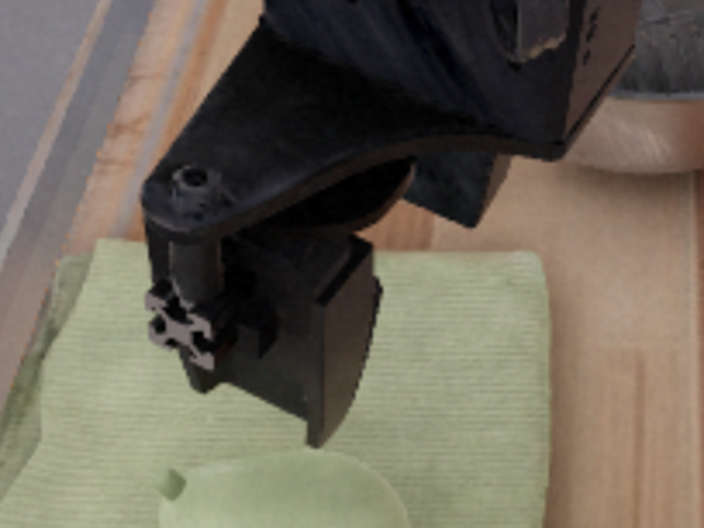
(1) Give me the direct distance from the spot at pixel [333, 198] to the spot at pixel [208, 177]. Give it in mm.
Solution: Roughly 21 mm
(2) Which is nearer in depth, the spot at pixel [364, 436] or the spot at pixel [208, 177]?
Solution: The spot at pixel [208, 177]
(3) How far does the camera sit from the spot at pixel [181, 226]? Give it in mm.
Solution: Roughly 193 mm
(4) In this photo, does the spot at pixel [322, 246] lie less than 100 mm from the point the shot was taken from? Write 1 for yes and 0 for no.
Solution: 0
